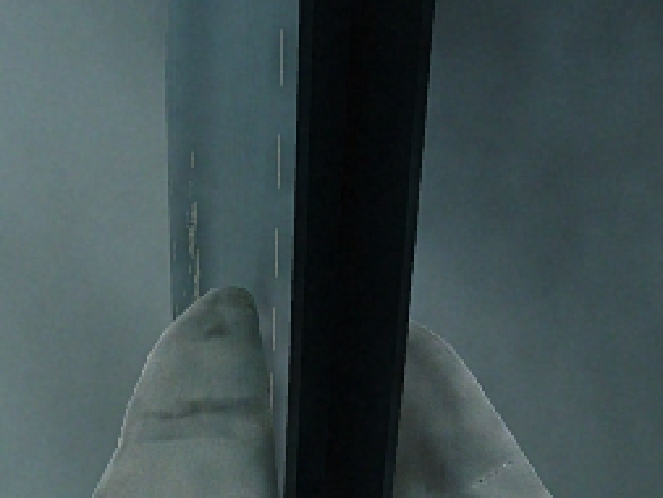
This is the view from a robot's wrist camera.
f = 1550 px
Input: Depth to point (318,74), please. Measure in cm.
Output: ~8.0 cm.
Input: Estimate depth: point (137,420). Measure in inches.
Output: ~4.1 in.
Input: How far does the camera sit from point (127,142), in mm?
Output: ~473 mm.
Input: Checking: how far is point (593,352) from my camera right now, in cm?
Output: ~32.9 cm.
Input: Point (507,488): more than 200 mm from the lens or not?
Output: No.
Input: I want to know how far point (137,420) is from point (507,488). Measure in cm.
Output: ~2.5 cm.
